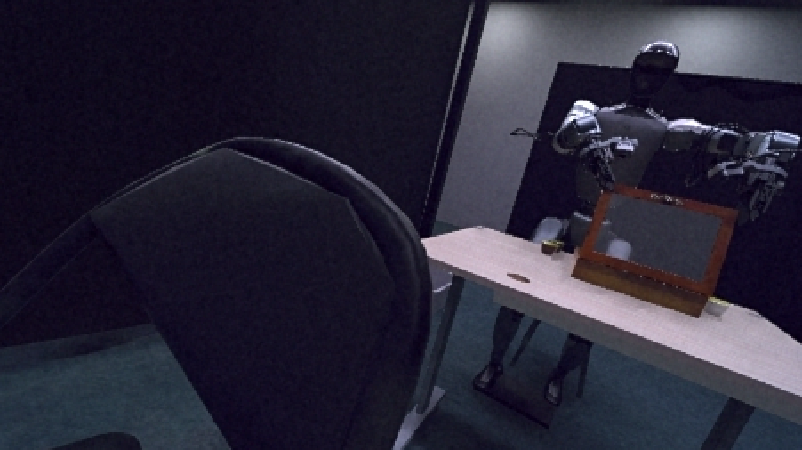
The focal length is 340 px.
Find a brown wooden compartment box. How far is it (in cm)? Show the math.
Location: (644, 225)
Edge pixels: (635, 298), (668, 195)
Size in pixels = √((668 − 635)² + (298 − 195)²) = 108 px
True size ≈ 23.6 cm
Depth = focal length × true size / size in pixels = 340 × 23.6 / 108 = 74.3 cm
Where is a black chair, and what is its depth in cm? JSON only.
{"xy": [290, 310], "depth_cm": 16.5}
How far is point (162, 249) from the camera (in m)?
0.250
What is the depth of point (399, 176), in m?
2.310
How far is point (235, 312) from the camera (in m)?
0.184
